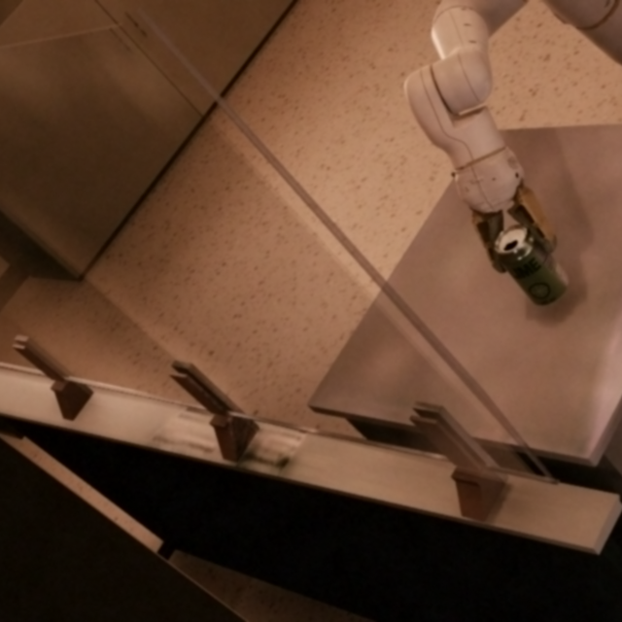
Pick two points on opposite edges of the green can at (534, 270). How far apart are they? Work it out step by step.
True span ≈ 12.8 cm
Edges: (503, 230), (558, 299)
Span in the image = √((558 - 503)² + (299 - 230)²) = 88 px
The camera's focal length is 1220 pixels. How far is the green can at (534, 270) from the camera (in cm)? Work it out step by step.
Depth = focal length × true span / span in the image = 1220 × 12.8 / 88 = 177.5 cm
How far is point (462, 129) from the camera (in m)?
1.67
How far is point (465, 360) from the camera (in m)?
1.84
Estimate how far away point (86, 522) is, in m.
0.92
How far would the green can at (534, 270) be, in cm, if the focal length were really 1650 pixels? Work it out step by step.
Depth = focal length × true span / span in the image = 1650 × 12.8 / 88 = 240.0 cm
